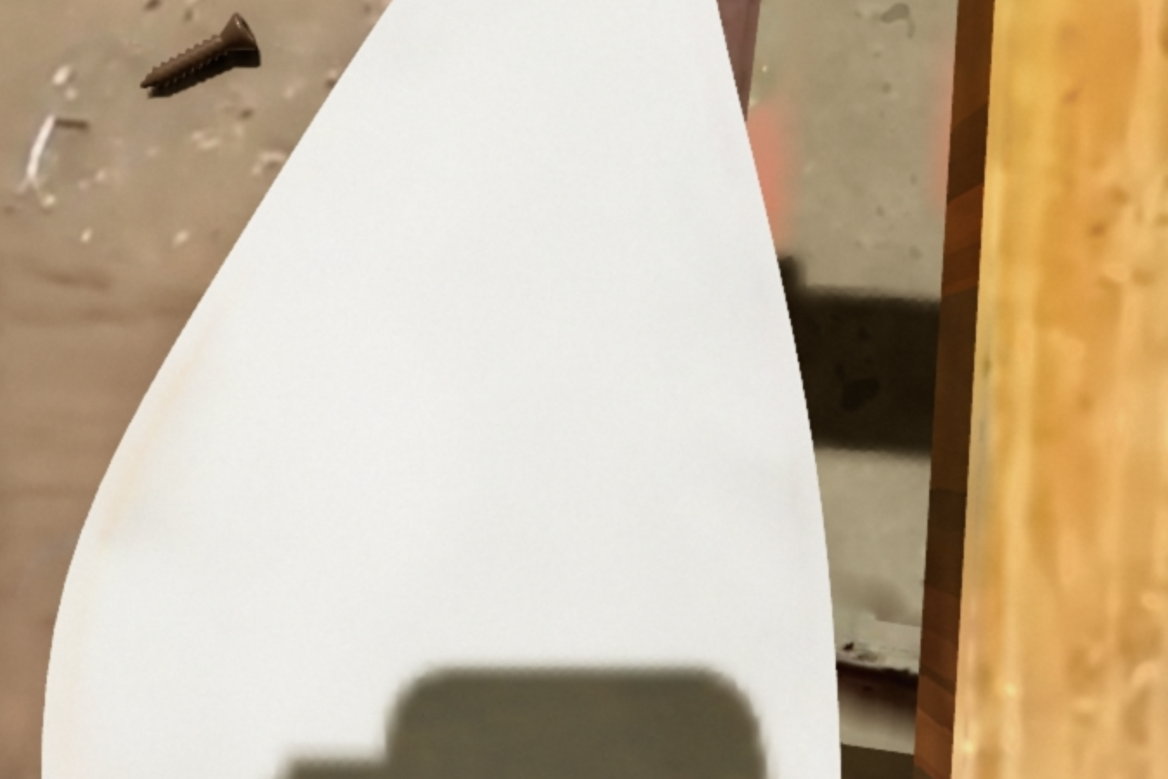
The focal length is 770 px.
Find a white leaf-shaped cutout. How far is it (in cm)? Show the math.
Location: (433, 691)
Edges: (150, 386), (802, 386)
Size in pixels = 802 − 150 = 652 px
Physical size ≈ 7.7 cm
Depth = focal length × physical size ÷ size in pixels = 770 × 7.7 ÷ 652 = 9.1 cm
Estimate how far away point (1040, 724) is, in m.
0.100
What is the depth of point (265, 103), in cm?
12.7
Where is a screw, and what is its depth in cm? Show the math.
Location: (187, 61)
Edges: (163, 84), (248, 27)
Size in pixels = √((248 − 163)² + (84 − 27)²) = 102 px
Physical size ≈ 1.7 cm
Depth = focal length × physical size ÷ size in pixels = 770 × 1.7 ÷ 102 = 12.8 cm
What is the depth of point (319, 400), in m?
0.090
